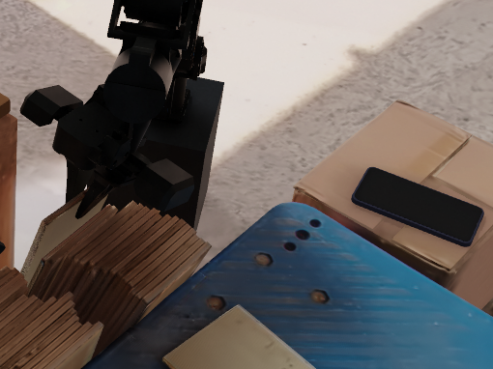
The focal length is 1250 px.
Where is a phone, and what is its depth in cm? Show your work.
Position in the image: (382, 186)
Endpoints: (358, 182), (477, 229)
Size in the image = √((477 - 358)² + (229 - 182)²) = 128 px
True size ≈ 13.9 cm
Distance from the camera = focal length × true size / size in the image = 1250 × 13.9 / 128 = 135.7 cm
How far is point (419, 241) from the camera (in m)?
1.389
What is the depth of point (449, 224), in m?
1.403
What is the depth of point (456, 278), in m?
1.380
